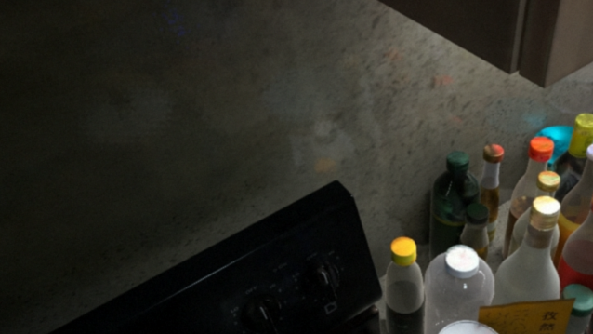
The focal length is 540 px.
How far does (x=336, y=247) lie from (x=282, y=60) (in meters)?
0.211

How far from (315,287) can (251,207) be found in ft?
0.428

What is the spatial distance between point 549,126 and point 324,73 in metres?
0.497

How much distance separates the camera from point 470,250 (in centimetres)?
65.4

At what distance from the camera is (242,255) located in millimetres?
547

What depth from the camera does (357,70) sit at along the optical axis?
61.4 cm

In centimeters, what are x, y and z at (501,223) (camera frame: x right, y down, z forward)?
(35.8, 9.9, 93.6)

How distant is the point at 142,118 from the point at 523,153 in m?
0.658

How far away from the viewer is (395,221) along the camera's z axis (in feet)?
2.708

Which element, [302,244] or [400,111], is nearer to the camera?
[302,244]

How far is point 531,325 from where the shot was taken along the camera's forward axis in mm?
674

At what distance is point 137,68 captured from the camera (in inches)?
18.94

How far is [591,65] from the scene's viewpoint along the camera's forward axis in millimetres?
856

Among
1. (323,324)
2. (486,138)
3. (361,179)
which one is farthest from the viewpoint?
(486,138)

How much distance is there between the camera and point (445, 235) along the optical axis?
2.662 feet

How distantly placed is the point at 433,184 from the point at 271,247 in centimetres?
33.2

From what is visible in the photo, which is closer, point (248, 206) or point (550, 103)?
point (248, 206)

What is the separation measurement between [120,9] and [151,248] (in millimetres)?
275

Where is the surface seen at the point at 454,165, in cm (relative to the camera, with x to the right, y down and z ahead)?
(21.7, -0.3, 73.5)

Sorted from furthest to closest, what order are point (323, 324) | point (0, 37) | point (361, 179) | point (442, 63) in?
point (361, 179)
point (442, 63)
point (323, 324)
point (0, 37)

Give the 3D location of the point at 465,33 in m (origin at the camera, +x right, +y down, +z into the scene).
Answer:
(0.097, -0.076, 0.308)

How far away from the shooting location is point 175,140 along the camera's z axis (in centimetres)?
54.3

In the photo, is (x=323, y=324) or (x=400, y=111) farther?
(x=400, y=111)
